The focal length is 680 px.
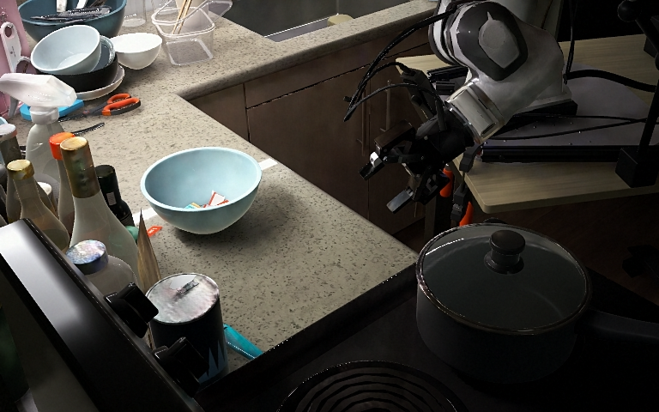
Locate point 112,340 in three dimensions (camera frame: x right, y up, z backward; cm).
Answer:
(-13.2, -8.2, -41.7)

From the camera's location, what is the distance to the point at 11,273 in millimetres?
473

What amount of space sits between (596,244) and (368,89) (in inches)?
42.25

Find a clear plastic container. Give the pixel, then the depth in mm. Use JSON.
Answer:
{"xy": [192, 42], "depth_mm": 1581}

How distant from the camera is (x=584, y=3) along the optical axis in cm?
218.9

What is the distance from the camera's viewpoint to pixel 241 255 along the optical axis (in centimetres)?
102.4

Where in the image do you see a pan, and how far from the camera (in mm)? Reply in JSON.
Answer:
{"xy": [499, 351], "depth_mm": 703}

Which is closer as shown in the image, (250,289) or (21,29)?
(250,289)

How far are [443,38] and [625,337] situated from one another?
532mm

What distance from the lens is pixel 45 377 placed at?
0.495 meters

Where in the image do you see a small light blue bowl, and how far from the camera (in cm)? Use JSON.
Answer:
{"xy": [60, 44], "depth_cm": 148.6}

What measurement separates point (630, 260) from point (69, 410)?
213.8 centimetres

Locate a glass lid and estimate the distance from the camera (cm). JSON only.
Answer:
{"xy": [548, 275], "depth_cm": 73.6}

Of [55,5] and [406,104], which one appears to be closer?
[55,5]

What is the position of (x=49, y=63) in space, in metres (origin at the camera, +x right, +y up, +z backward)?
(-0.601, 0.305, -1.469)

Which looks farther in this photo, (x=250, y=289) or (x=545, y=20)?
(x=545, y=20)

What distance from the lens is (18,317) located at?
495 millimetres

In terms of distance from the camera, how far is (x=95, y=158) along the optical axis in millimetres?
1267

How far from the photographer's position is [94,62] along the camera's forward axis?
142.8 cm

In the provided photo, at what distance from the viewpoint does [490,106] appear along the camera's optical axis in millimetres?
997

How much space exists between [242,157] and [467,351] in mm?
537
